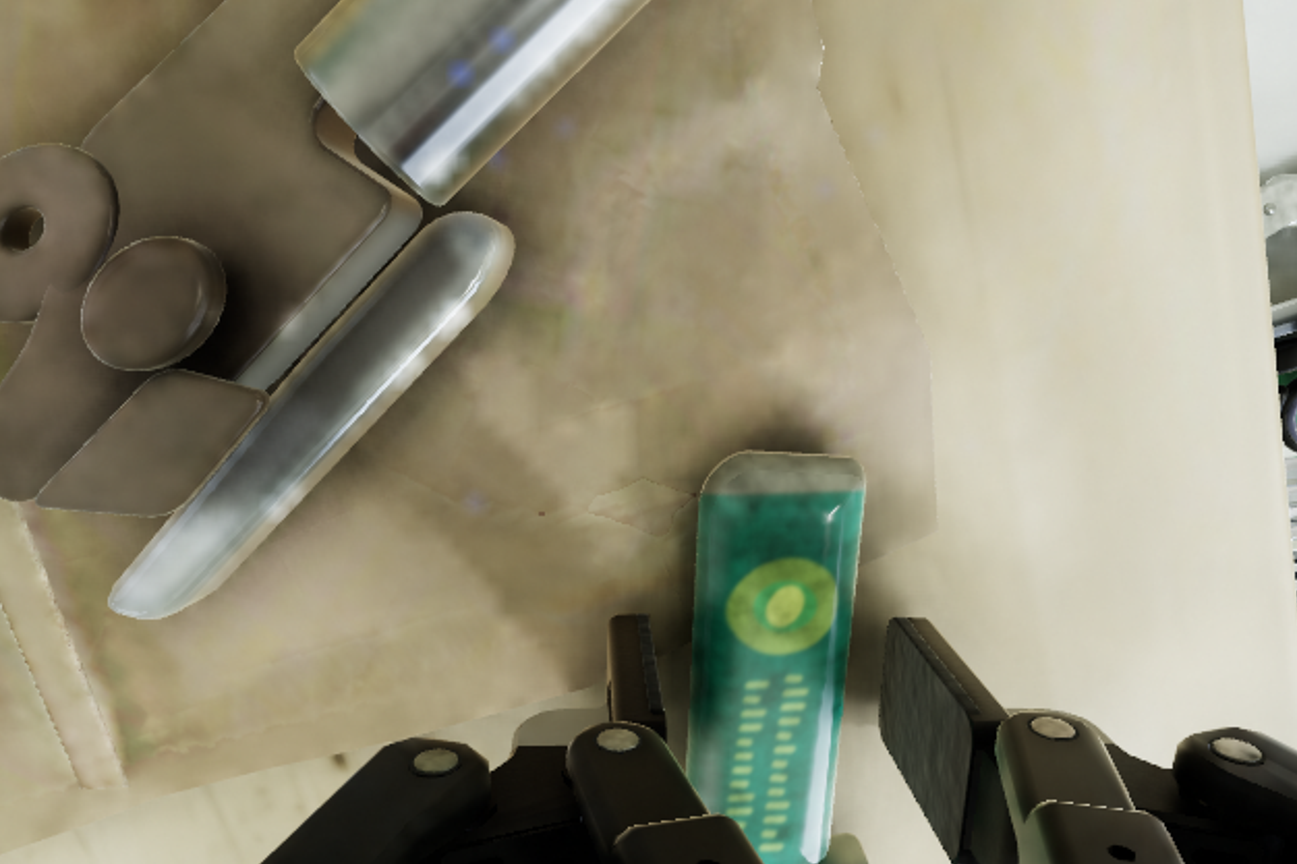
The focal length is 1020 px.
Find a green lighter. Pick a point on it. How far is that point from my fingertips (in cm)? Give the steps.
Where the fingertips would meet: at (762, 666), depth: about 16.7 cm
Green lighter: at (806, 572), depth: about 14.9 cm
Ahead = object depth - fingertip depth = 14.9 - 16.7 = -1.8 cm
Right of the fingertips: about 0.4 cm
Down from the fingertips: about -1.6 cm
Distance = sqrt(ahead^2 + right^2 + down^2) = sqrt((-1.8)^2 + 0.4^2 + (-1.6)^2) = 2.4 cm
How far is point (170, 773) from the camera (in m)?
0.165
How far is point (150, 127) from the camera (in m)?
0.114
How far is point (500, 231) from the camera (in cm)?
13.1
